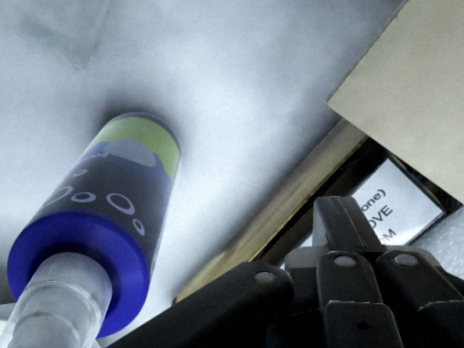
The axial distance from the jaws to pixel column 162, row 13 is 0.16 m.
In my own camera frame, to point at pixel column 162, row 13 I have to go up.
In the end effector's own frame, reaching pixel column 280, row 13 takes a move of 0.00 m to the left, 0.05 m up and 0.16 m forward.
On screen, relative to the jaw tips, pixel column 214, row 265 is lower.
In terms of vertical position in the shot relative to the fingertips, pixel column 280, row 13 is further up.
